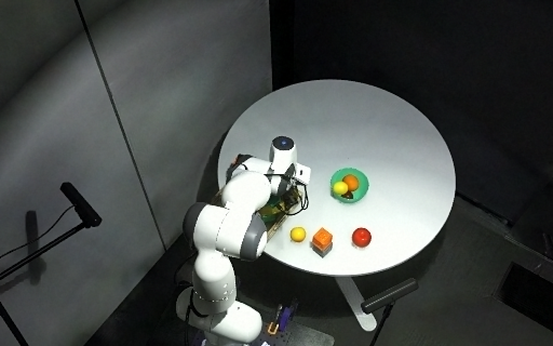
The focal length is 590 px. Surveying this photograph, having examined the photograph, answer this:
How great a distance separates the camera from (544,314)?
9.523 ft

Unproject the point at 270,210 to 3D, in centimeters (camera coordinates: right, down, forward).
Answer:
(-2.1, 13.2, 209.1)

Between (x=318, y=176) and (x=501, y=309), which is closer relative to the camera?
(x=318, y=176)

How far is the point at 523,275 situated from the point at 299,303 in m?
1.152

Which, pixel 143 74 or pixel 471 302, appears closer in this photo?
pixel 143 74

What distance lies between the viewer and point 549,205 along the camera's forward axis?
2.763m

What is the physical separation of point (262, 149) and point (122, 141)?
1.979 feet

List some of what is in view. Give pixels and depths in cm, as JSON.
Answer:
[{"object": "orange block", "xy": [321, 240], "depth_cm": 220.0}, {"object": "green bowl", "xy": [358, 173], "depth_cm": 241.6}, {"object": "red fruit", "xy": [361, 238], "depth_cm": 224.2}]

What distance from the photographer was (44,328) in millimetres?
2473

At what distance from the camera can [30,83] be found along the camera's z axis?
5.803 ft

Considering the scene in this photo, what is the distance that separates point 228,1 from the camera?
2470 millimetres

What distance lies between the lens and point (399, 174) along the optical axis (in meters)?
2.492

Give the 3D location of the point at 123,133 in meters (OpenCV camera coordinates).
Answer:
(-0.592, -0.153, 2.291)

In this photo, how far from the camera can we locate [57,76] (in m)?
1.847

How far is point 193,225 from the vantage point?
1.461 metres

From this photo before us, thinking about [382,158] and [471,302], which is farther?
[471,302]

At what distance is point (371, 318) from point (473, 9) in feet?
4.914

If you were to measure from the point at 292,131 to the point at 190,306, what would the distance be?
46.59 inches
